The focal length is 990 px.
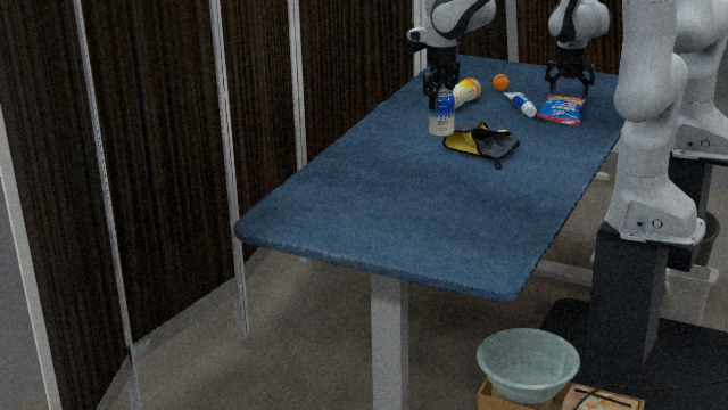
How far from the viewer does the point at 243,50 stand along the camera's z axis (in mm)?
2900

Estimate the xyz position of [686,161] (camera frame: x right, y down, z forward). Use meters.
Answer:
(0.858, -0.117, 2.642)

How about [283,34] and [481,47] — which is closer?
[283,34]

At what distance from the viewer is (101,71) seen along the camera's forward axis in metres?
2.407

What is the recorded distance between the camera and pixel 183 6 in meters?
2.582

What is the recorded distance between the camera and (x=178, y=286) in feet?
9.275

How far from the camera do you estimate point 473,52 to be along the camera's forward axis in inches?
145.44

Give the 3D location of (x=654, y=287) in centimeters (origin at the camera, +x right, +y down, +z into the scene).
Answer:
(67.5, 19.2, 230.8)

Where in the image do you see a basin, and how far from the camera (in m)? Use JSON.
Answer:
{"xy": [534, 365], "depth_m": 2.556}

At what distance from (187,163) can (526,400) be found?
1108 millimetres

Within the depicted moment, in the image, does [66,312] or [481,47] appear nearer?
[66,312]

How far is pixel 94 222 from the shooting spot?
243.1 centimetres

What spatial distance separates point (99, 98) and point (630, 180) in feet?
4.178

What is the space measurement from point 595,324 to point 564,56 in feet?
3.014

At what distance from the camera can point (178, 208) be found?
2751mm

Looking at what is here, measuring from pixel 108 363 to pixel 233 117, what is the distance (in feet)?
2.614

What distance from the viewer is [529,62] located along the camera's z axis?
3826mm

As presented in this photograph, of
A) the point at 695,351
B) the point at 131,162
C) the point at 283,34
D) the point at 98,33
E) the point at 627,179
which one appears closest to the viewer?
the point at 627,179
